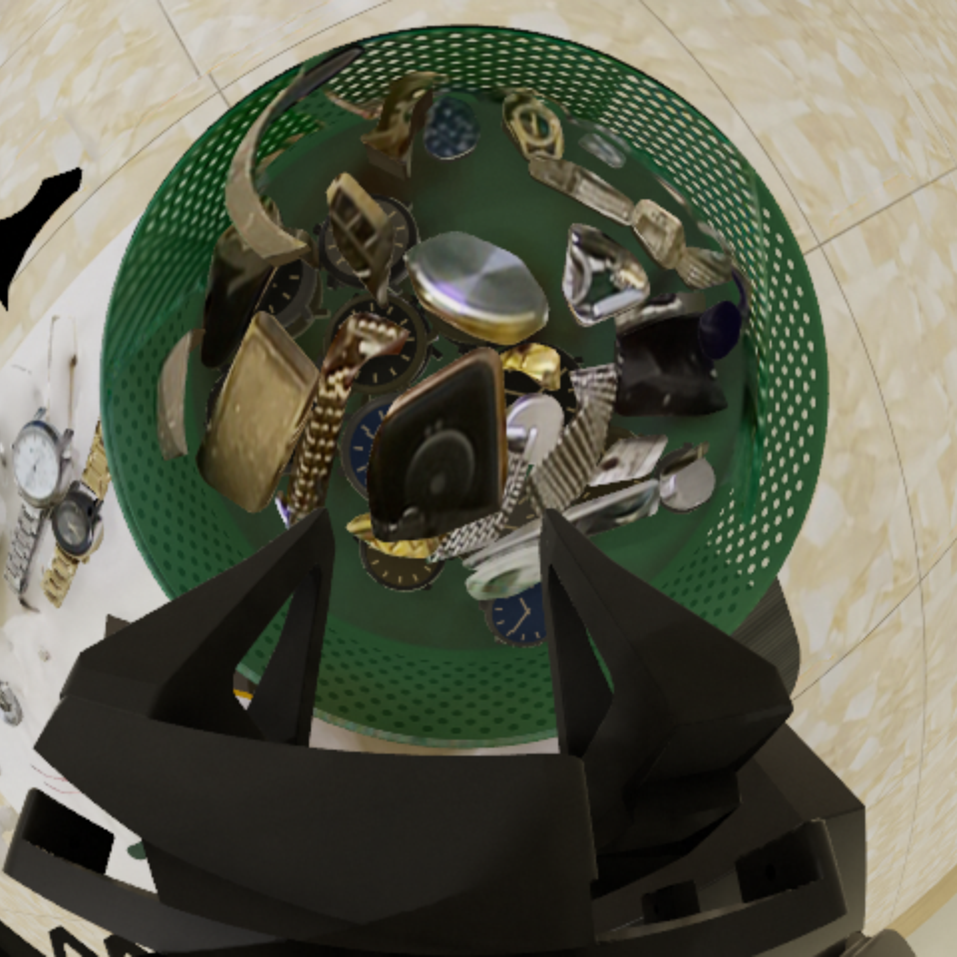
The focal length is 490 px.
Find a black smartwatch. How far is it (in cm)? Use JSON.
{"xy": [443, 481], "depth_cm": 14.6}
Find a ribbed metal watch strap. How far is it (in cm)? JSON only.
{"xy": [569, 451], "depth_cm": 16.3}
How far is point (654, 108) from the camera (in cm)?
12.0
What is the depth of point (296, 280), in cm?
14.5
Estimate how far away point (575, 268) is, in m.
0.156
